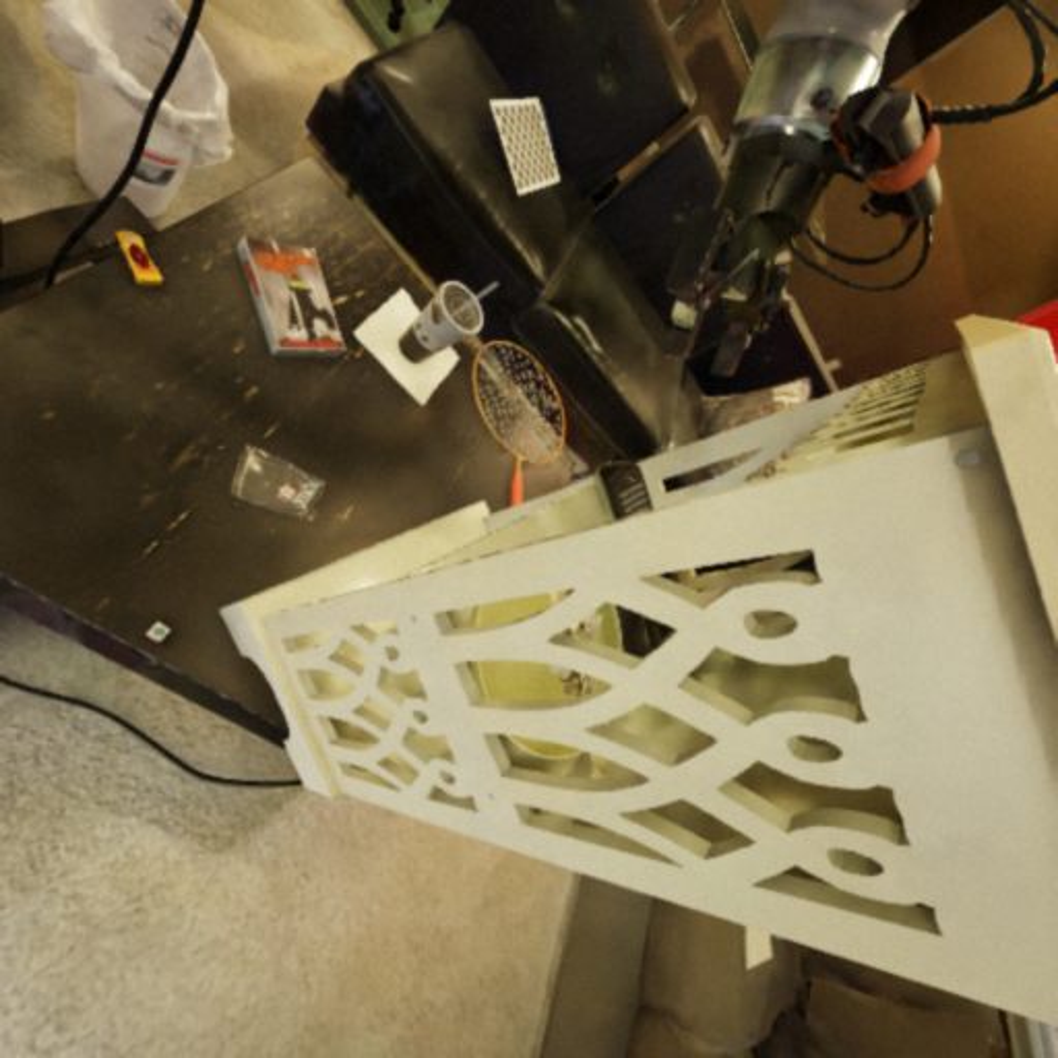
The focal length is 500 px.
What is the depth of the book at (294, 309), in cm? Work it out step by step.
Actual span ≈ 17.9 cm
Edge pixels: (273, 241), (310, 357)
Span in pixels = √((310 − 273)² + (357 − 241)²) = 122 px
Depth = focal length × actual span ÷ span in pixels = 500 × 17.9 ÷ 122 = 73.4 cm
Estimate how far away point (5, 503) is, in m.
0.514
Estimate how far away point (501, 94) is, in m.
1.373
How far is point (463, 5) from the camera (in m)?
1.316
